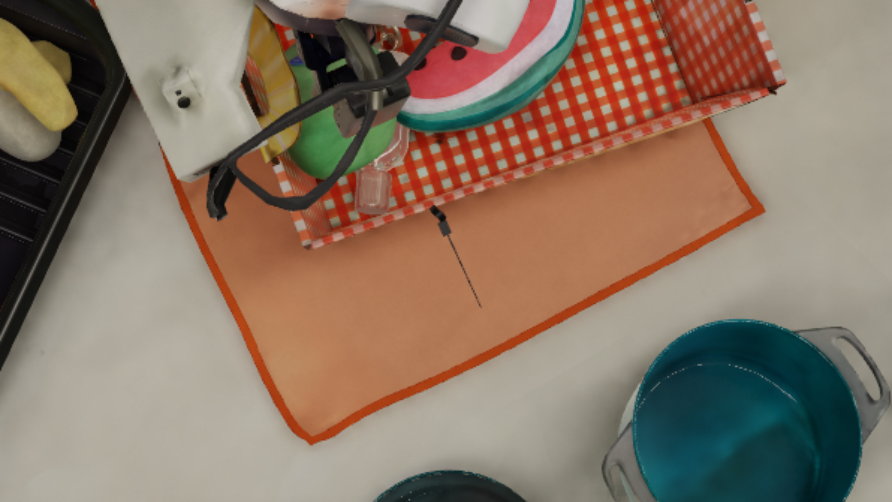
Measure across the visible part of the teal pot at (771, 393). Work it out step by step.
True size ≈ 12.9 cm
Edges: (625, 410), (887, 410)
Size in pixels = 887 - 625 = 262 px
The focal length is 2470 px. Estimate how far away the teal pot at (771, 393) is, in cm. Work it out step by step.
Depth = focal length × true size / size in pixels = 2470 × 12.9 / 262 = 121.6 cm
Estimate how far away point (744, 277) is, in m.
1.316
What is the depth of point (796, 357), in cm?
125.0
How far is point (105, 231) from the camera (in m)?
1.320
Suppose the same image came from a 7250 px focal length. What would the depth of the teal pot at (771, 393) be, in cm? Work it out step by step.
Depth = focal length × true size / size in pixels = 7250 × 12.9 / 262 = 357.0 cm
